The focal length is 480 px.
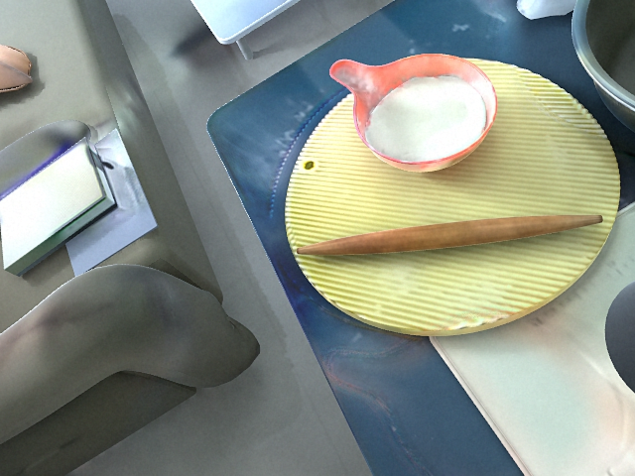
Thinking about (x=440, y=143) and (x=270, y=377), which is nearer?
(x=440, y=143)

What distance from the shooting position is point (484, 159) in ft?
2.011

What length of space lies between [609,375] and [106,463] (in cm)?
141.4

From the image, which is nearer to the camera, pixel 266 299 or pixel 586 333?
pixel 586 333

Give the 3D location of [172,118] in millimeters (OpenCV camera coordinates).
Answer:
(-626, -514, 2047)

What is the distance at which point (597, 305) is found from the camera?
0.518 metres

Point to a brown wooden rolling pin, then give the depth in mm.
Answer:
(515, 227), 533 mm

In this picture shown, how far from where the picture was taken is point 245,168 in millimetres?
747

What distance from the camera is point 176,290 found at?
1.111 meters

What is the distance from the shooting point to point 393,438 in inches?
20.24

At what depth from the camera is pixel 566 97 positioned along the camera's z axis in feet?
2.045

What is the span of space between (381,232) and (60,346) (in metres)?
0.726

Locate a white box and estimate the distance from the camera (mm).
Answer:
[48,212], 1208 mm

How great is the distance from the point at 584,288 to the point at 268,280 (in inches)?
43.97

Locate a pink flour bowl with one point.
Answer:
[418, 113]

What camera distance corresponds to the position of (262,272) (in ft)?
5.152

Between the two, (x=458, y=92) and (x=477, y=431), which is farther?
(x=458, y=92)

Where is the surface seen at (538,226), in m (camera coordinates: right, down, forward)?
(0.236, -0.012, 0.529)

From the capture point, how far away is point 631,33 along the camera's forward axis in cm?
65.4

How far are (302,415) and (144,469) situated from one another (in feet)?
1.633
